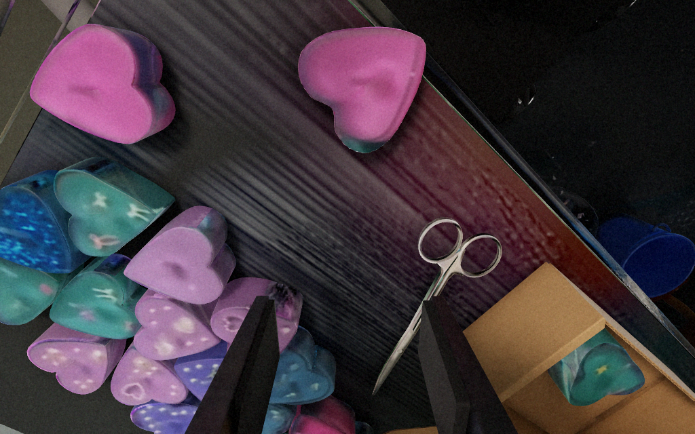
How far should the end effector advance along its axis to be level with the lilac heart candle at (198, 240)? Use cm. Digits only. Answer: 3.6
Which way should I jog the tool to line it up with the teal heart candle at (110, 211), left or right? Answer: left
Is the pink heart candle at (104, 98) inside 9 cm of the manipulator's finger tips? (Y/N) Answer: N.
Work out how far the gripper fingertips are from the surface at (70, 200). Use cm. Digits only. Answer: 12.6
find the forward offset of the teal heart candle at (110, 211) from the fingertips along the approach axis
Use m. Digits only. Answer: 0.040
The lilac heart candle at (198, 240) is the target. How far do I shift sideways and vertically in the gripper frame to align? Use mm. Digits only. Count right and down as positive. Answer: [-64, -15]
